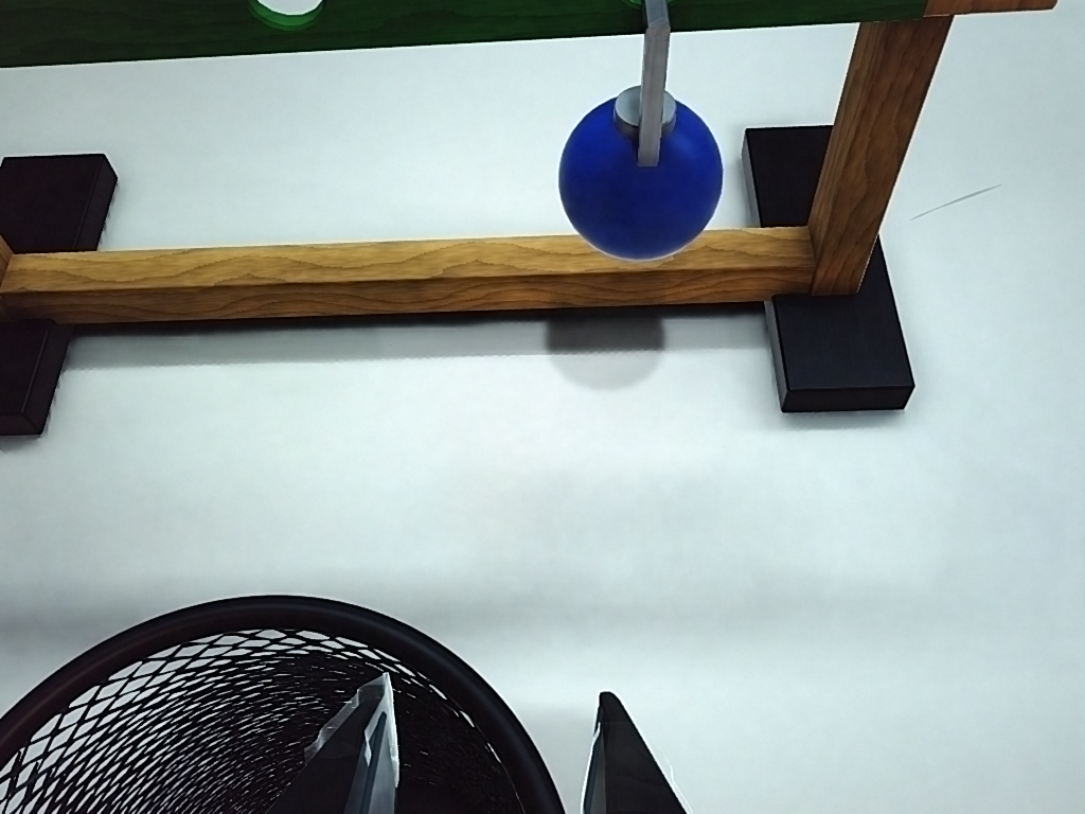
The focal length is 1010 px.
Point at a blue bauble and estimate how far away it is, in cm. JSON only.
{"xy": [637, 182], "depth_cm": 19.3}
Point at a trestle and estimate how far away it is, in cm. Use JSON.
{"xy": [817, 210], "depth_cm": 27.1}
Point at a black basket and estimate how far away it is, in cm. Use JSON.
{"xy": [439, 789], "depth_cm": 22.8}
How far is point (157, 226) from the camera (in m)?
0.326
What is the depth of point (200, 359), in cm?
29.7
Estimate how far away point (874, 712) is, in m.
0.235
